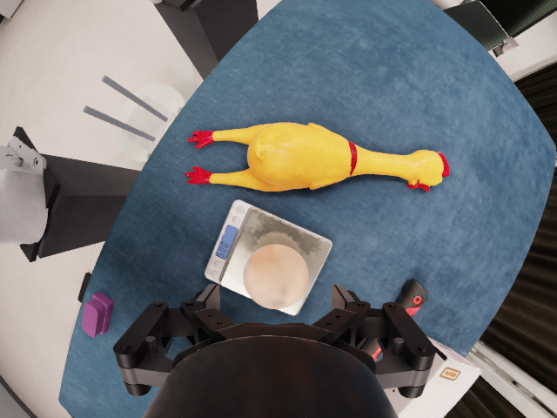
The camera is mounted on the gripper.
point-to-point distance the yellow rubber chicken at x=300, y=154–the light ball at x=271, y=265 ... 10.4 cm
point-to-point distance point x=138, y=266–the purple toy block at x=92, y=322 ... 11.9 cm
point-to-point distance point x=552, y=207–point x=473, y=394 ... 42.6 cm
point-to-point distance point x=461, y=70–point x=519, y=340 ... 48.6 cm
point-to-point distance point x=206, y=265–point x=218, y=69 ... 25.1 cm
